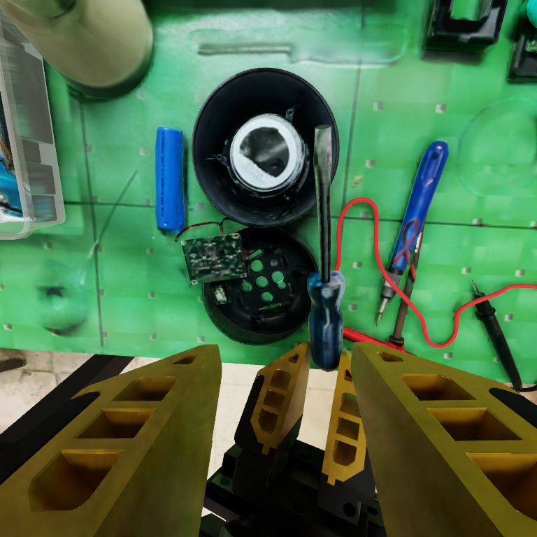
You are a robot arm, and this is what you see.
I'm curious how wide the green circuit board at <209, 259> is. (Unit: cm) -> 4.7
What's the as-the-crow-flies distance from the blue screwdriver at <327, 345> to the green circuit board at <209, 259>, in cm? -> 11.4
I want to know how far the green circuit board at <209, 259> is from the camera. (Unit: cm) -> 22.1
